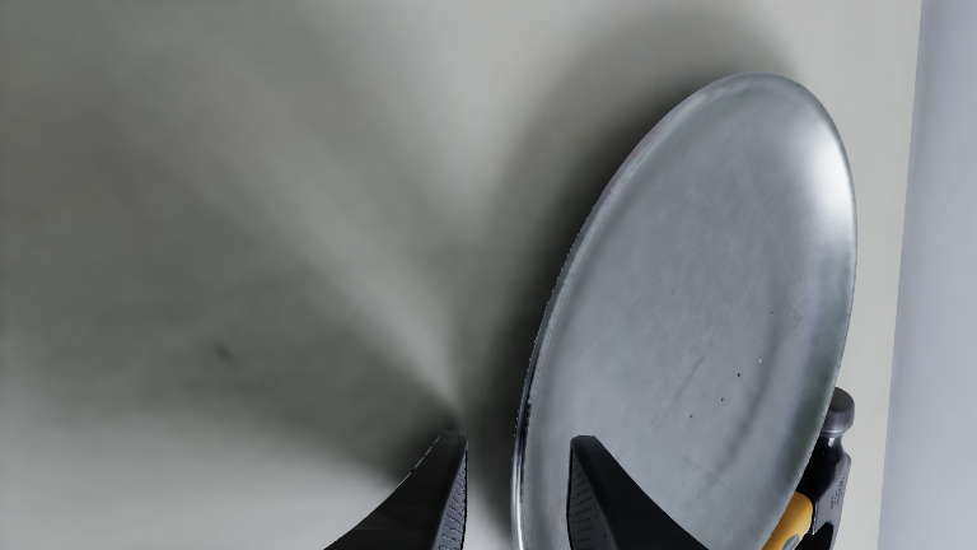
[request] How far are the gripper fingertips from the spot at x=617, y=69, in cm?
[reply] The fingertips are 10.6 cm from the spot at x=617, y=69.
[request] In which lateral direction, left or right, does the spot at x=468, y=92 sit relative to the gripper?
[reply] My answer: left.
[request] What is the depth gap between the gripper fingertips and the spot at x=517, y=31, along the approach direction only, in cm?
[reply] 1.3 cm or so.
[request] Estimate how far from the lens the spot at x=468, y=92 is. Use cm.
[reply] Depth: 10.1 cm.
[request] The gripper should point straight at the spot at x=517, y=31. How far must it move in each in-plane direction, in cm?
[reply] Approximately 0.2 cm to the left and 10.1 cm up.
